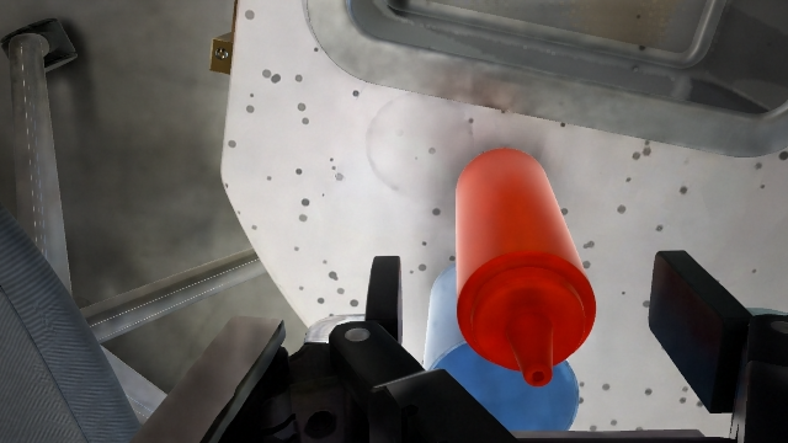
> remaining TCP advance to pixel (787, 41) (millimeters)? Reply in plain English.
For the fingertips to be even with pixel (787, 41), the arm must advance 92 mm.
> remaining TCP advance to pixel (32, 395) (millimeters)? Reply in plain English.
For the fingertips to be even with pixel (32, 395), the arm must advance 183 mm.
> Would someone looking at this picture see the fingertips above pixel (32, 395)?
Yep.
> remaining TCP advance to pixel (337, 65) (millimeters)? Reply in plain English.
For the fingertips to be even with pixel (337, 65), the arm must advance 77 mm.
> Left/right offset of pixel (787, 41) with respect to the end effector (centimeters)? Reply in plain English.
The left-right offset of pixel (787, 41) with respect to the end effector is 10.6 cm right.
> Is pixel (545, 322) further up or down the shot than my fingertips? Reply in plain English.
Pixel (545, 322) is further down in the shot.
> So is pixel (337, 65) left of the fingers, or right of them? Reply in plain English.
To bring the tool in line with pixel (337, 65), nudge it left.
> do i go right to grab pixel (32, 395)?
Nope
